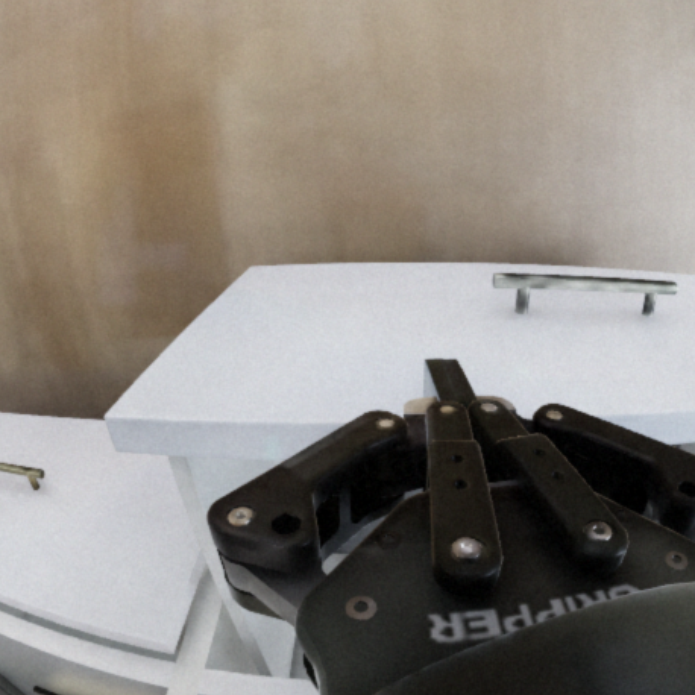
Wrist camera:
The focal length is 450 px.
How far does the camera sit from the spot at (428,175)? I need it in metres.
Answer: 0.450 m
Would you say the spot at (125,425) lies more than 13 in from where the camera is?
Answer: No
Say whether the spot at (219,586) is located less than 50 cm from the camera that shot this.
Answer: Yes
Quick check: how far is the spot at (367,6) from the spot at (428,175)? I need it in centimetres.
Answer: 20.0 cm
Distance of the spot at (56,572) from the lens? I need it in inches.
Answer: 10.9 in
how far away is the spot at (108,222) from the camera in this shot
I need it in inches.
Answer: 19.3 in
